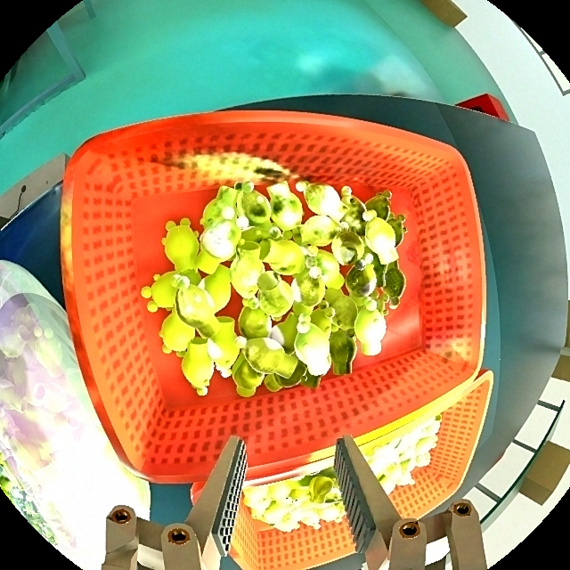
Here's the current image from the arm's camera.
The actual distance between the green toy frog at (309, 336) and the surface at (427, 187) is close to 24.0 cm.
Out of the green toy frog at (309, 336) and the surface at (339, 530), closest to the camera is the green toy frog at (309, 336).
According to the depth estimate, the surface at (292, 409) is 21.9 cm from the camera.
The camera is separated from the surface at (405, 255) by 28.4 cm.
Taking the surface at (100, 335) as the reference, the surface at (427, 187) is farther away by 11.3 cm.
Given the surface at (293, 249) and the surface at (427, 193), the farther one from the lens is the surface at (427, 193).
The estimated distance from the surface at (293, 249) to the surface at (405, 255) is 16.8 cm.
